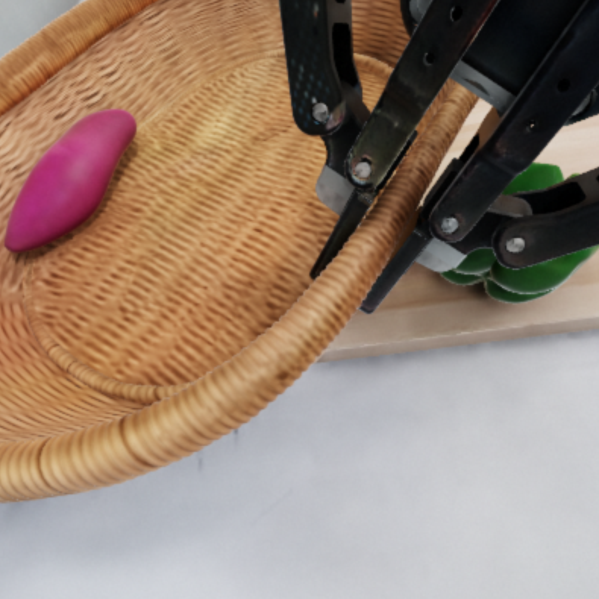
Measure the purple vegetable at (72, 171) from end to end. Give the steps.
Physical span ≈ 9.9 cm
Endpoints: (33, 250), (105, 109)
Apparent span = √((105 - 33)² + (250 - 109)²) = 158 px
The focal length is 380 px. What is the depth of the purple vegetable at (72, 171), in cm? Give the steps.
Distance = focal length · physical span / apparent span = 380 · 9.9 / 158 = 23.8 cm
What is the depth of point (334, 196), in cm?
12.2
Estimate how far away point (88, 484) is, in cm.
9.7
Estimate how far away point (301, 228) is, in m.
0.21
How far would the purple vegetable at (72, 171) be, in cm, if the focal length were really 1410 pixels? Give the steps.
Distance = focal length · physical span / apparent span = 1410 · 9.9 / 158 = 88.3 cm
